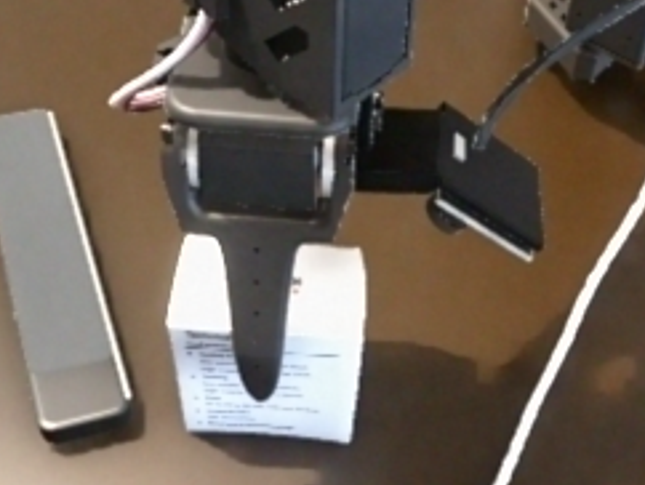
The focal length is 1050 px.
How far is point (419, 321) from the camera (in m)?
0.40
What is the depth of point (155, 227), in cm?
41.9
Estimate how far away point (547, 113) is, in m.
0.49
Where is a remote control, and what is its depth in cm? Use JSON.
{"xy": [51, 273], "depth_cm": 38.3}
